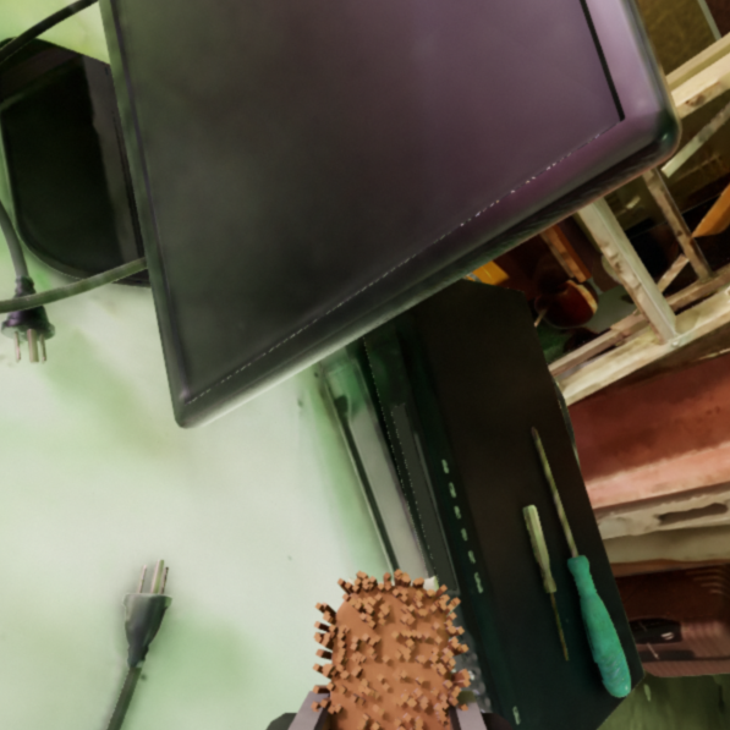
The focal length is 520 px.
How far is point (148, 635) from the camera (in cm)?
30.6
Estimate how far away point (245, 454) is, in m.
0.403
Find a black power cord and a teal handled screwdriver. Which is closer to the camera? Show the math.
Black power cord: pixel (144, 631), depth ~ 30.4 cm
Teal handled screwdriver: pixel (618, 680), depth ~ 46.5 cm
Compare the depths: 30.4 < 46.5
Closer: black power cord
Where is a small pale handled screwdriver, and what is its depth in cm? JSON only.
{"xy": [536, 537], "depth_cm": 46.2}
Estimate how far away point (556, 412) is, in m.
0.575
